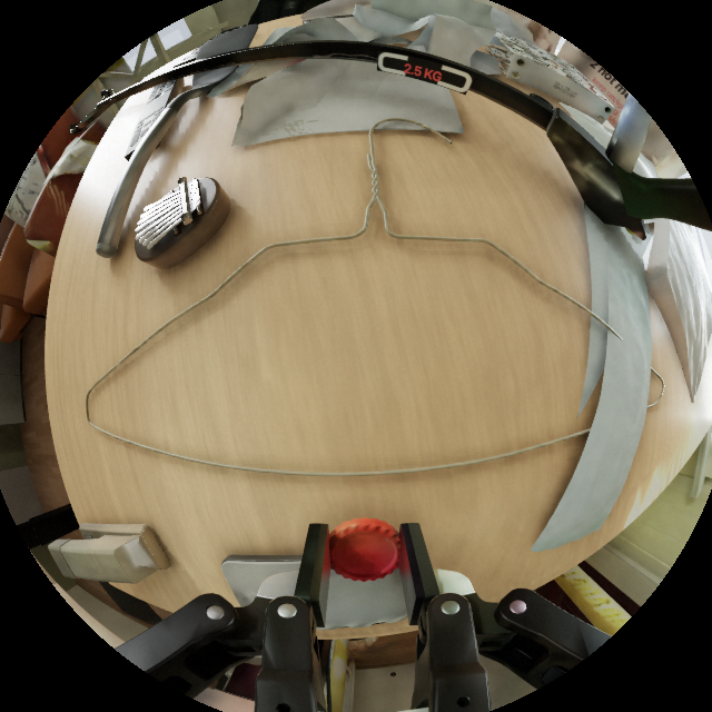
Q1. Of the two, the thumb piano at (187, 228) and the surface at (137, 218), which one is farther back?
A1. surface at (137, 218)

Q2. What's the camera's distance to the blue-grey paper at (590, 503), in millimeters? Digits only.
A2. 101

Q3. Tell me the distance from the viewpoint to the surface at (605, 268). Use millimeters. Digits only.
A3. 117

Q4. Where along the depth axis is the wire hanger at (372, 156), counting from the camera, in millimeters? Digits only.
A4. 125

Q5. depth from camera for the surface at (326, 300)
Use millimeters. Digits only.
A5. 125

Q6. please estimate depth for the surface at (324, 98)
Use millimeters. Digits only.
A6. 137

Q7. How far does the surface at (642, 391) lie from the point of view of this shot, in millimeters? Digits only.
A7. 106

